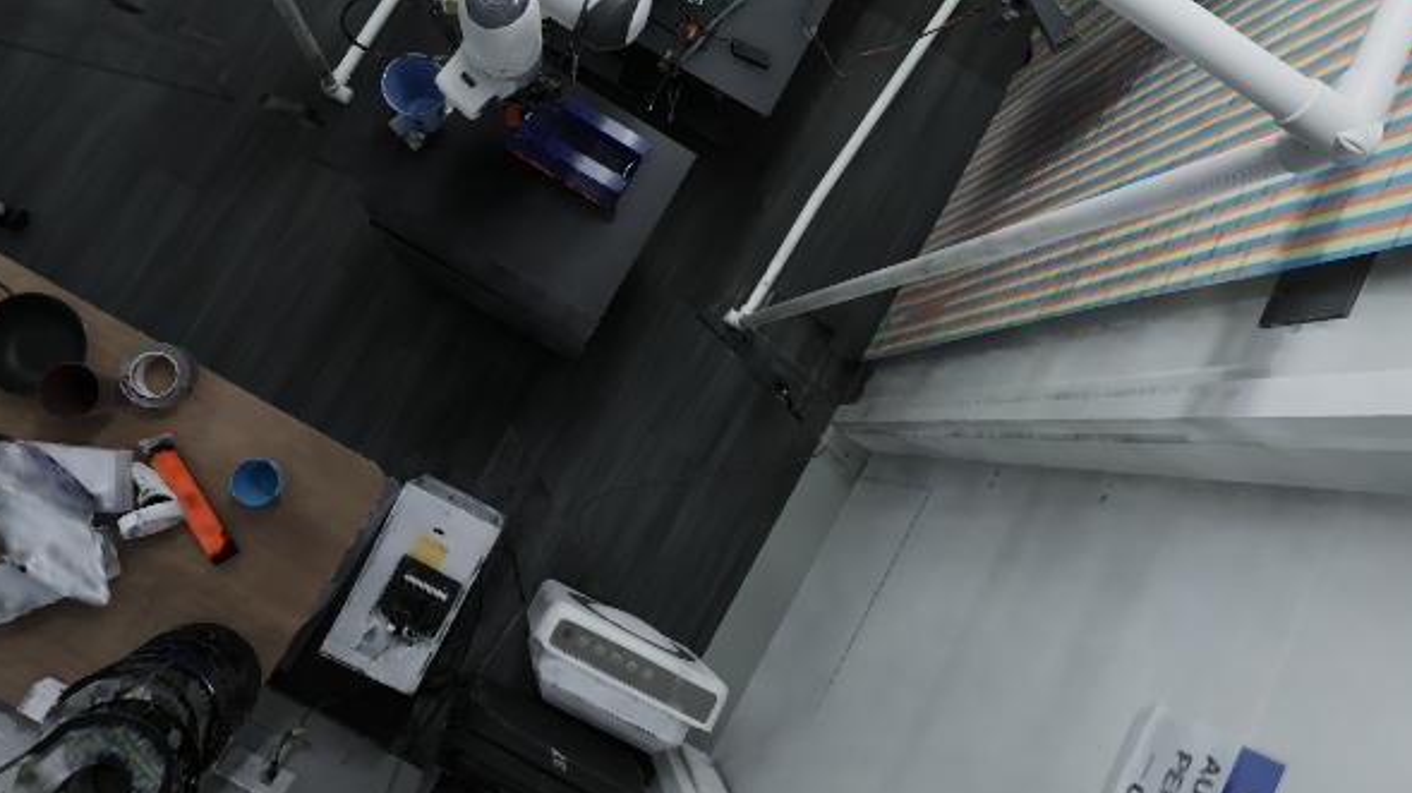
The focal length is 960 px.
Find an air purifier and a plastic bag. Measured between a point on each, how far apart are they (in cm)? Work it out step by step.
Air purifier: at (658, 705), depth ~ 196.1 cm
Plastic bag: at (27, 537), depth ~ 149.4 cm
Offset across the image ~ 107.1 cm
Depth offset = 196.1 - 149.4 = 46.7 cm
Distance = sqrt(offset across the image**2 + depth offset**2) = sqrt(107.1**2 + 46.7**2) = 116.8 cm
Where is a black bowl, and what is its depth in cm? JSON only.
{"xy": [22, 350], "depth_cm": 159.9}
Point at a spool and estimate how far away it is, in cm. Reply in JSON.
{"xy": [58, 787], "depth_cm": 118.8}
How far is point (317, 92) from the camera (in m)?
2.419
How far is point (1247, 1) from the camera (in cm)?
152.7
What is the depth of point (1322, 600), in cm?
100.0
